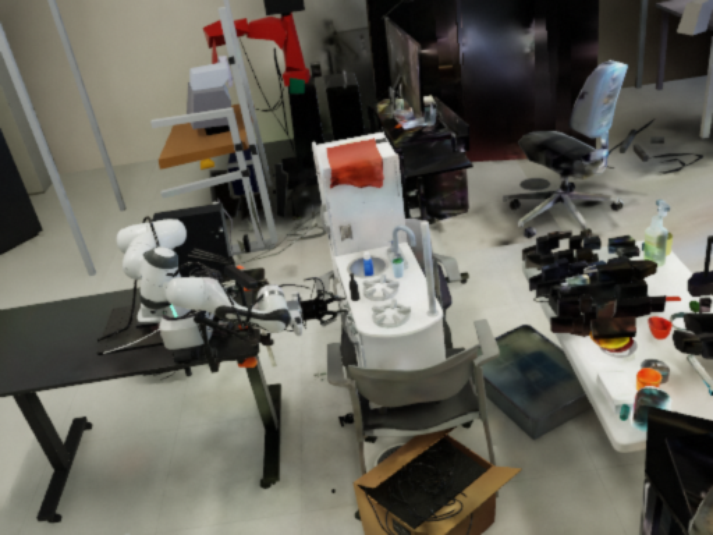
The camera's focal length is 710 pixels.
The camera sees the spray bottle at (656,254) at a depth of 2.93 meters.
The z-distance from the camera to the red cloth at (350,159) is 2.70 meters.
Judging by eye, the spot at (393,499) is 2.53 meters from the camera.
The spot at (510,439) has a depth from the camera of 3.09 meters.
The camera sees the spot at (632,265) at a depth of 2.79 meters.
